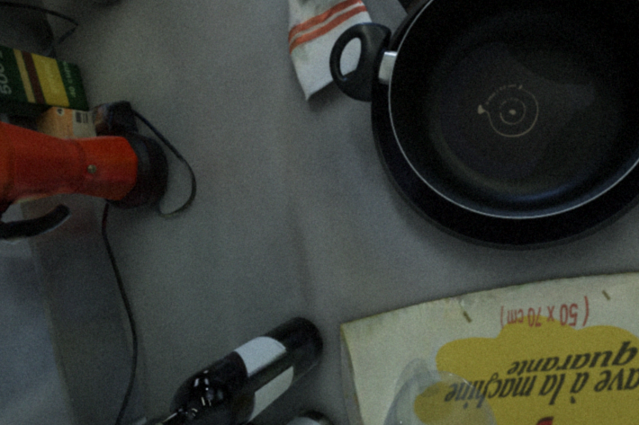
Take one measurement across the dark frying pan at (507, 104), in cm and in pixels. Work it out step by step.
True span ≈ 14.1 cm
Edge pixels: (459, 63), (549, 141)
Apparent span = √((549 - 459)² + (141 - 63)²) = 119 px
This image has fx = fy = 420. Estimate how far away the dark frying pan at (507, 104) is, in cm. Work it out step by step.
Depth = focal length × true span / apparent span = 420 × 14.1 / 119 = 49.8 cm
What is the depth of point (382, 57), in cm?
44.4
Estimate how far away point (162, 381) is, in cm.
69.1
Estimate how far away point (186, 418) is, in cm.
38.5
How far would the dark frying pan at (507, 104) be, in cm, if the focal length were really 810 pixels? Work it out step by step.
Depth = focal length × true span / apparent span = 810 × 14.1 / 119 = 96.0 cm
